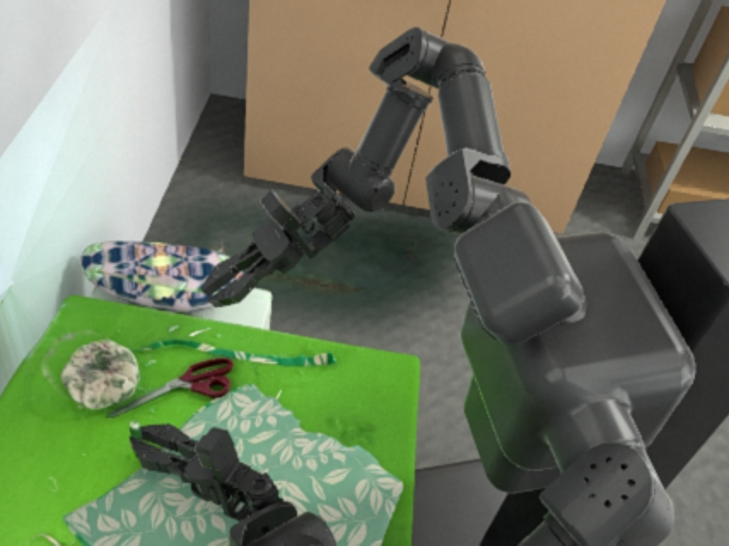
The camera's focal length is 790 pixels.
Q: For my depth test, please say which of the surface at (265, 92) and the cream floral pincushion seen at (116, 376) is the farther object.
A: The surface at (265, 92).
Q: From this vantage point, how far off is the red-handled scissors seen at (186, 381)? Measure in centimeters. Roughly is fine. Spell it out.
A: One hundred forty-one centimetres.
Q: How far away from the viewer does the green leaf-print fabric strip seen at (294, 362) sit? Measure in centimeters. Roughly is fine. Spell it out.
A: One hundred forty-eight centimetres.
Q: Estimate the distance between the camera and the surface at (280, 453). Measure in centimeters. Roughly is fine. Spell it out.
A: One hundred thirty-five centimetres.
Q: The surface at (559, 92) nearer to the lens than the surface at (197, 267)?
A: No.
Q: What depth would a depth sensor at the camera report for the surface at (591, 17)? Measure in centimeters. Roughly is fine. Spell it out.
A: Two hundred thirty-two centimetres.
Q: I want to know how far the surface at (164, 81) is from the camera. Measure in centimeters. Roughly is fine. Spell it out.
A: Two hundred fifty-nine centimetres.
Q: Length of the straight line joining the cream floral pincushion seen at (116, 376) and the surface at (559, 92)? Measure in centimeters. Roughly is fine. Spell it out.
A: One hundred seventy-three centimetres.
